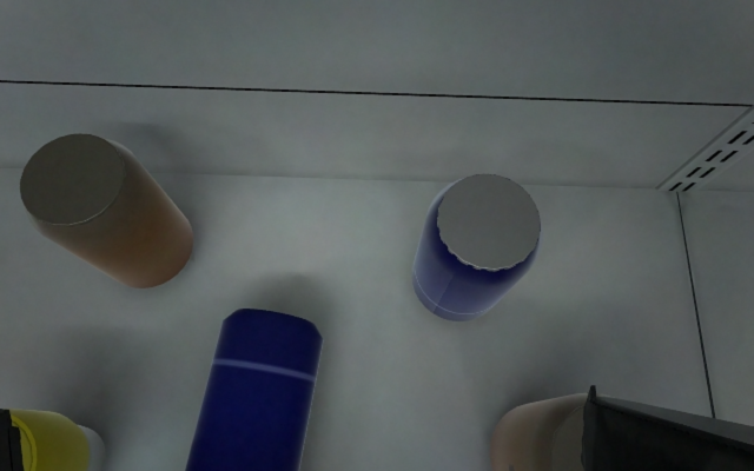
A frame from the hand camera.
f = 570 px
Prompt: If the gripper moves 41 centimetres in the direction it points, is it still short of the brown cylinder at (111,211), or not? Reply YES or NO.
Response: NO

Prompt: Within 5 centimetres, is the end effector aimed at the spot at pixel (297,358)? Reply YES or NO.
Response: NO

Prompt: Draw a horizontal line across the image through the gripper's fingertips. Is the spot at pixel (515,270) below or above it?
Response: above

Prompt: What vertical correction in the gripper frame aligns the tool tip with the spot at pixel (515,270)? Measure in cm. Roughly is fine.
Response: down by 2

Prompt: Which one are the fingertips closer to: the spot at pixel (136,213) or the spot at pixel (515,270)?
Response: spot at pixel (515,270)

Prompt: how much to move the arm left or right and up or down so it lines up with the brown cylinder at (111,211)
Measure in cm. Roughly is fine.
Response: left by 13, up by 1

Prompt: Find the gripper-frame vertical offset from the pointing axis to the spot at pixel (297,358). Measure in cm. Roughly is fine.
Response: down by 8

